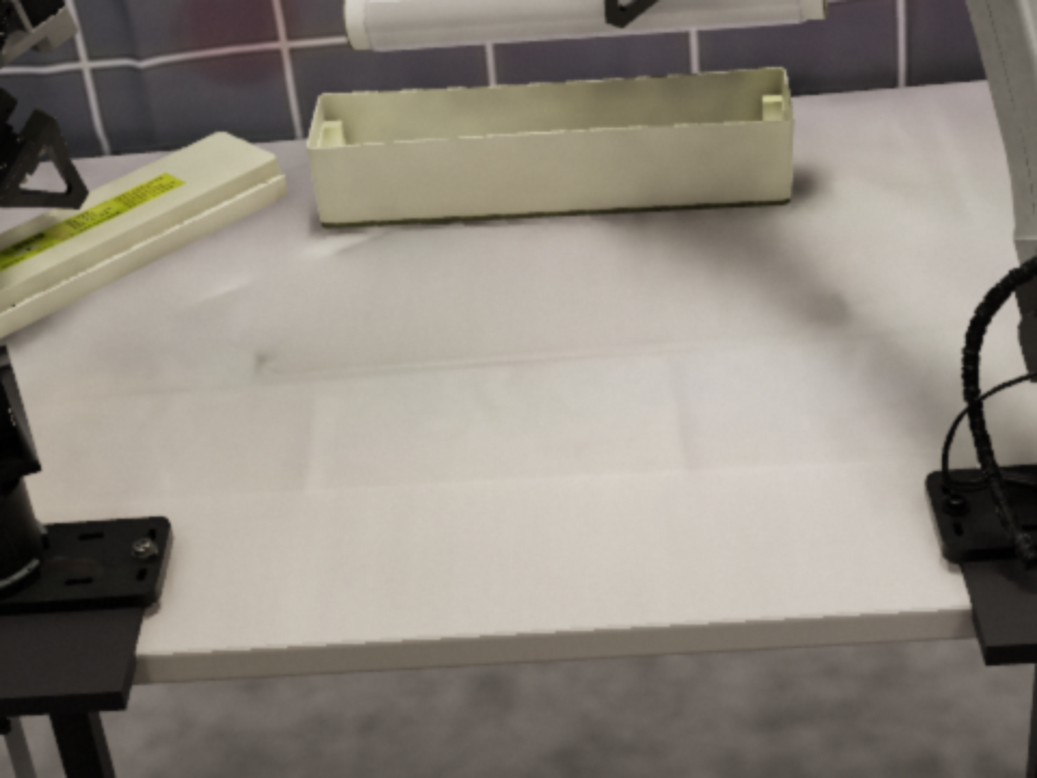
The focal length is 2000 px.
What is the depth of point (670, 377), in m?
1.24
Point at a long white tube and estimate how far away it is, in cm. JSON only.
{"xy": [428, 5], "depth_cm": 139.1}
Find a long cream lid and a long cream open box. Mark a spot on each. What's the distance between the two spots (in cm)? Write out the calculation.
Long cream lid: at (204, 171), depth ≈ 146.7 cm
Long cream open box: at (476, 145), depth ≈ 139.3 cm
Difference in the image plane ≈ 19.8 cm
Depth difference = 146.7 - 139.3 = 7.4 cm
Total distance = √(difference in the image plane² + depth difference²) = √(19.8² + 7.4²) = 21.1 cm
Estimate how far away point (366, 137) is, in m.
1.49
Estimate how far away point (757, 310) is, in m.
1.29
